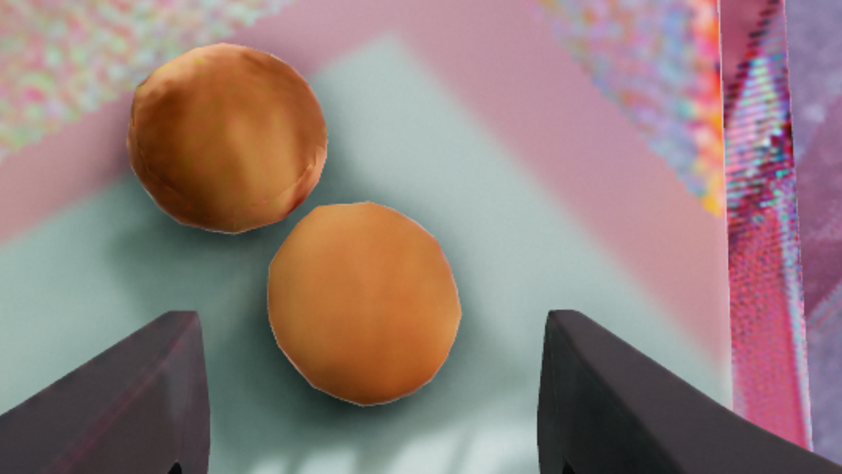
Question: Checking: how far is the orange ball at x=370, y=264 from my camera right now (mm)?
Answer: 123 millimeters

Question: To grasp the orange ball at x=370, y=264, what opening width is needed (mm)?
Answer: 21 millimeters

